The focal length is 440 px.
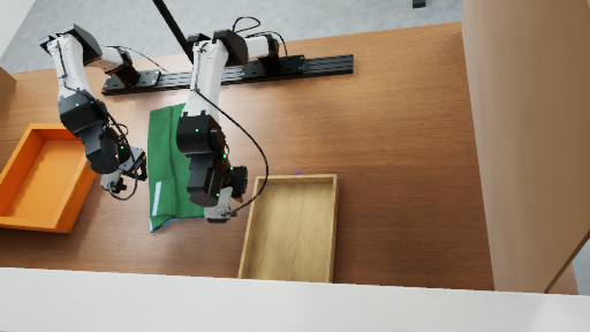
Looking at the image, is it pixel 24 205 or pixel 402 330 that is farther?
pixel 24 205

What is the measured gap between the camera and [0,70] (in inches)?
64.78

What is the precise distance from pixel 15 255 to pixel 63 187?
0.228m

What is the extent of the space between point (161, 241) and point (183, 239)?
0.206ft

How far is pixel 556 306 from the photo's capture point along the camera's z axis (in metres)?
0.532

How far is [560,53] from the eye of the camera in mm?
439

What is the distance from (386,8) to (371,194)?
1.740 meters

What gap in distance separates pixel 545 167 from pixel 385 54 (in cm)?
86.8

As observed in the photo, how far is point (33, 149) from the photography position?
1439mm

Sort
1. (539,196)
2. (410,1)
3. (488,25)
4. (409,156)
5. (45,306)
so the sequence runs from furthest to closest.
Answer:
(410,1)
(409,156)
(488,25)
(45,306)
(539,196)

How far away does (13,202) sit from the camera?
137.2cm

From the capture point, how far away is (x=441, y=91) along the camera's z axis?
1.191 metres

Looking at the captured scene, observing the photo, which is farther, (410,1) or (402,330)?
(410,1)

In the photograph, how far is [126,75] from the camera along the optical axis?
1.430 meters

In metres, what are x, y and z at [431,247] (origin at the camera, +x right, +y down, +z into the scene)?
(0.301, 0.179, 0.981)

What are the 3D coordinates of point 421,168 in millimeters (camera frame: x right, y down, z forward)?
(308, 7, 1087)

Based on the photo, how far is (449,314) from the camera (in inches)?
21.76

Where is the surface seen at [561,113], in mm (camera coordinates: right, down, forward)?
(266, -52, 444)

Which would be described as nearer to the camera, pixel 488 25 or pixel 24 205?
pixel 488 25

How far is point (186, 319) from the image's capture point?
2.045 ft

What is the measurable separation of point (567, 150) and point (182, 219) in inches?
37.59

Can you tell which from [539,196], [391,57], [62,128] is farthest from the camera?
[62,128]

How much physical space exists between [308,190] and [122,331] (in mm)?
594
